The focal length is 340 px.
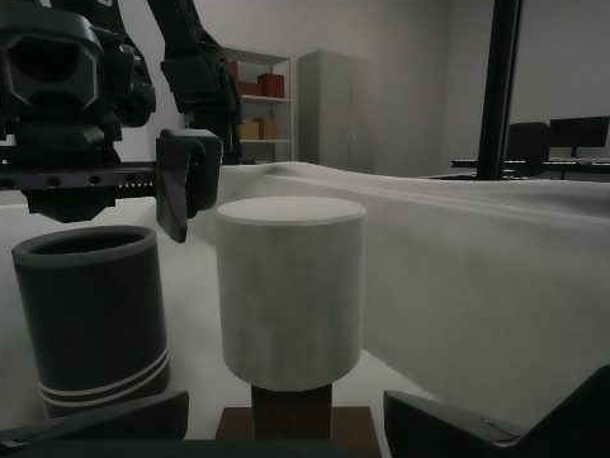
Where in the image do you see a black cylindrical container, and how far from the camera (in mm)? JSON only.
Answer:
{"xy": [90, 310], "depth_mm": 128}

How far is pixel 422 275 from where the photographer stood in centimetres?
17.8

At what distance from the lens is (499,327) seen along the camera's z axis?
0.145m

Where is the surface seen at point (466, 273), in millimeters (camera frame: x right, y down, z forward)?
(76, 21, 160)

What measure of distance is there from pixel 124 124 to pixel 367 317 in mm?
278

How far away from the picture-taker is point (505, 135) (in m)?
0.348

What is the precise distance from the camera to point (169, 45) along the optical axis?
0.426 metres

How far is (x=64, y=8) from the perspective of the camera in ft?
0.923

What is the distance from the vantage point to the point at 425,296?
0.574 feet

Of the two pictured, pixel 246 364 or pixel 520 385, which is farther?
pixel 520 385

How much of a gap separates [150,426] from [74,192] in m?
0.190

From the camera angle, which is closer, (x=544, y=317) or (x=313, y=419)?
(x=313, y=419)

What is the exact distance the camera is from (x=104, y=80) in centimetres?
20.7

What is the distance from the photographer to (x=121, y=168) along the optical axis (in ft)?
0.726

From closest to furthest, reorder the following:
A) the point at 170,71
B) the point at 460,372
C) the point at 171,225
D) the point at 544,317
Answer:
the point at 544,317 < the point at 460,372 < the point at 171,225 < the point at 170,71

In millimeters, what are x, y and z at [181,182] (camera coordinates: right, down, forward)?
(-74, -28, 204)

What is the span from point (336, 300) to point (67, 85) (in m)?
0.207

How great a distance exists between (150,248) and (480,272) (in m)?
0.148
